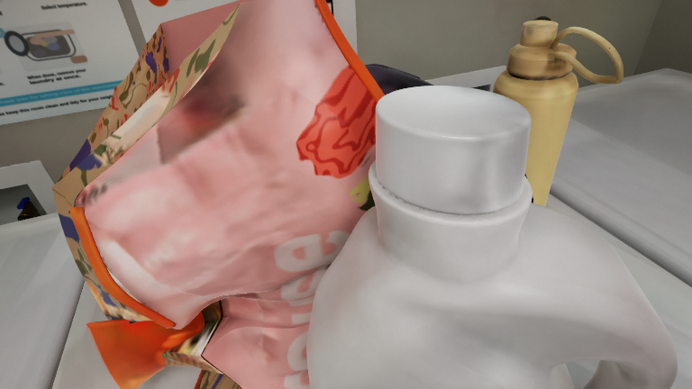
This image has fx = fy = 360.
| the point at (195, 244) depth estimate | 19.5cm |
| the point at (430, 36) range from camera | 85.6cm |
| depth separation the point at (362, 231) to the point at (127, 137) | 3.4cm |
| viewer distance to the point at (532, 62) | 39.3cm |
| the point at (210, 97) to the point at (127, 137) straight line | 6.9cm |
